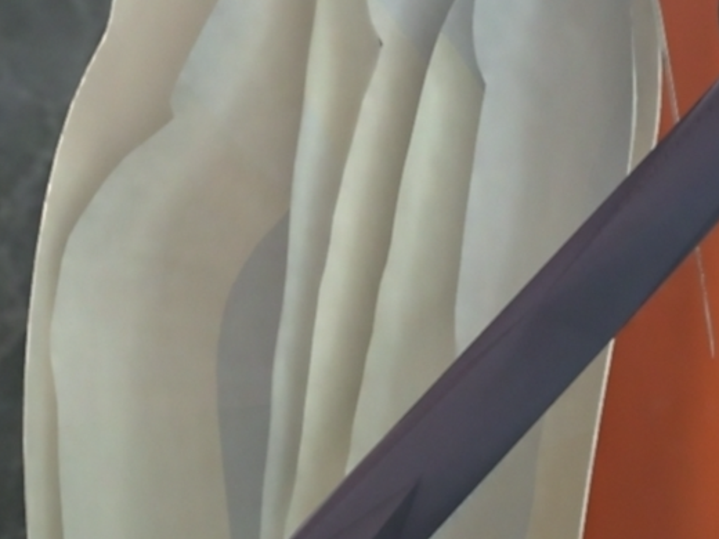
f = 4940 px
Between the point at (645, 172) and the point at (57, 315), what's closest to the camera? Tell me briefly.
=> That's the point at (645, 172).
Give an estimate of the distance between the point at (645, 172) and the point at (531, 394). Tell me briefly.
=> Roughly 1.6 cm.
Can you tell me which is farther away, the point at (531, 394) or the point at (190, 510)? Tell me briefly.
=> The point at (190, 510) lies farther out.
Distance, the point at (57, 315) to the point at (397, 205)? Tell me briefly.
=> About 3.7 cm.
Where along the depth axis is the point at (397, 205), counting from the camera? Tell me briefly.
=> The depth is 51.5 cm.
